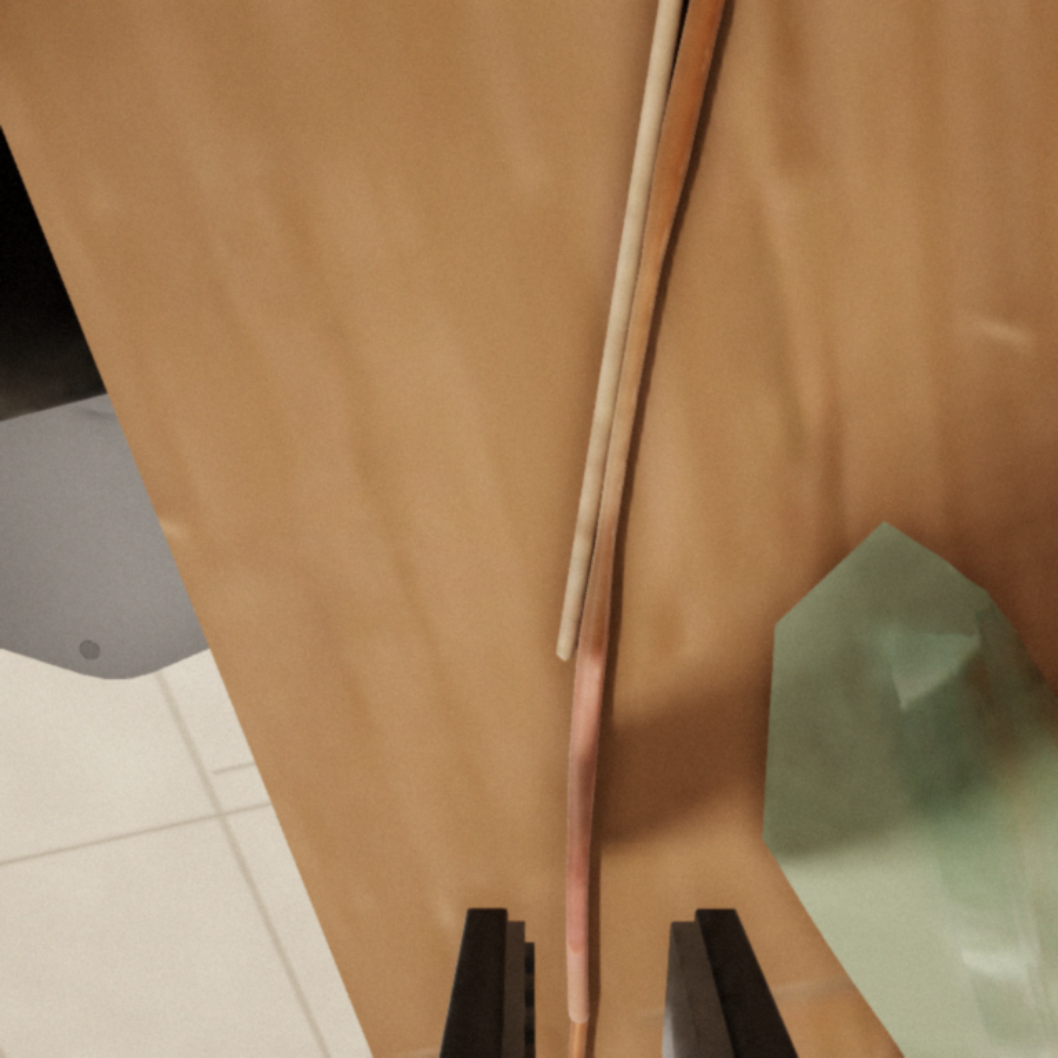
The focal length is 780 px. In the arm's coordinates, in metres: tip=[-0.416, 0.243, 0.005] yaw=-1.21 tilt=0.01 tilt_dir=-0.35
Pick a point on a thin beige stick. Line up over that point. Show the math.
Thin beige stick: at (604, 413)
Where the gripper would land: (586, 860)
Gap right in the picture ≈ 0.001 m
Gap up in the picture ≈ 0.063 m
Picture right, in the arm's axes = (cos(yaw), sin(yaw)) = (cos(-1.21), sin(-1.21)) = (0.353, -0.936)
Picture up, in the arm's axes = (-sin(yaw), cos(yaw)) = (0.936, 0.353)
Move = gap right · picture right + gap up · picture up = 0.001 · (0.353, -0.936) + 0.063 · (0.936, 0.353) = (0.059, 0.021) m
New position = tip + move = (-0.416, 0.243) + (0.059, 0.021) = (-0.357, 0.264) m
Length of the move = √(0.059² + 0.021²) = 0.063 m
Lined up to begin with (within 0.02 m)? 0.063 ≥ 0.02, so no
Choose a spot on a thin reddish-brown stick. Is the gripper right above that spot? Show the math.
Thin reddish-brown stick: at (598, 616)
Where the gripper would land: (586, 860)
Gap right in the picture ≈ 0.001 m
Gap up in the picture ≈ 0.037 m
Picture right, in the arm's axes = (cos(yaw), sin(yaw)) = (cos(-1.21), sin(-1.21)) = (0.353, -0.936)
Picture up, in the arm's axes = (-sin(yaw), cos(yaw)) = (0.936, 0.353)
Move = gap right · picture right + gap up · picture up = 0.001 · (0.353, -0.936) + 0.037 · (0.936, 0.353) = (0.035, 0.012) m
New position = tip + move = (-0.416, 0.243) + (0.035, 0.012) = (-0.381, 0.255) m
Length of the move = √(0.035² + 0.012²) = 0.037 m
Lined up (within 0.02 m)? 0.037 ≥ 0.02, so no
